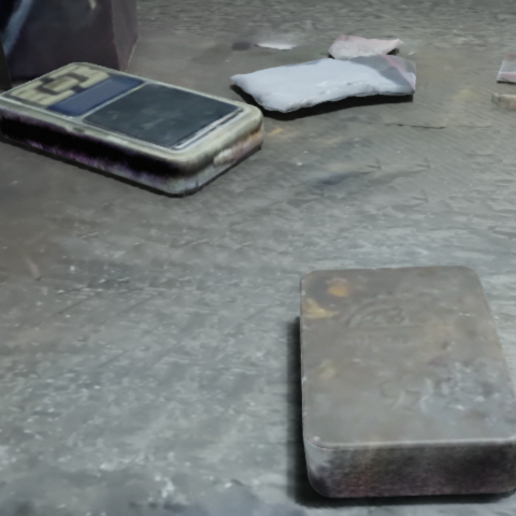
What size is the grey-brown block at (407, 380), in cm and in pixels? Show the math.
True span ≈ 6.2 cm
Edge pixels: (301, 384), (511, 377)
Apparent span = √((511 - 301)² + (384 - 377)²) = 210 px
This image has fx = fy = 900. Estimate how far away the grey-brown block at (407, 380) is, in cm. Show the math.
Distance from the camera = focal length × true span / apparent span = 900 × 6.2 / 210 = 26.6 cm
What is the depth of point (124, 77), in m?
0.448
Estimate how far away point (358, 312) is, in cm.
29.0
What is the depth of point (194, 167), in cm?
38.7
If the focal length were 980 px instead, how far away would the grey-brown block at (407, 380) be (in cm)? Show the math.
Distance from the camera = focal length × true span / apparent span = 980 × 6.2 / 210 = 28.9 cm
